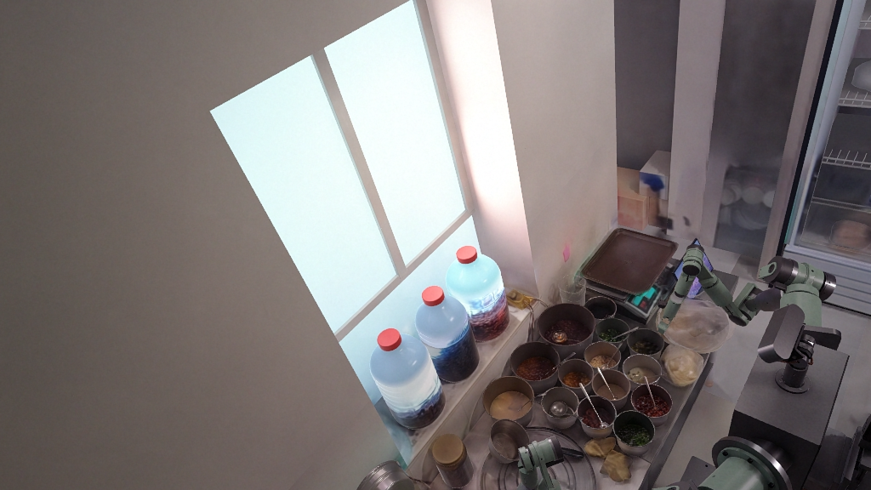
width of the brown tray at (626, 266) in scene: 0.30 metres
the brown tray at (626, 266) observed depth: 2.28 metres
